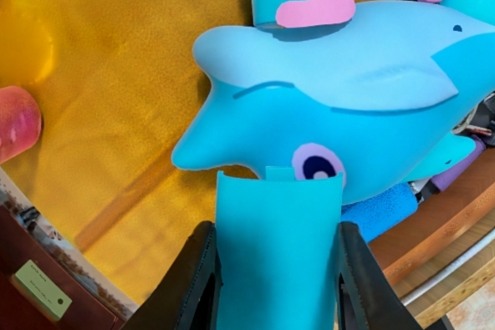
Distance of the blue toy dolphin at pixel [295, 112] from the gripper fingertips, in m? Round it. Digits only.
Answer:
0.04
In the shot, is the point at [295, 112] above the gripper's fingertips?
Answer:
yes
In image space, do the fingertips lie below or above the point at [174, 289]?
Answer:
above
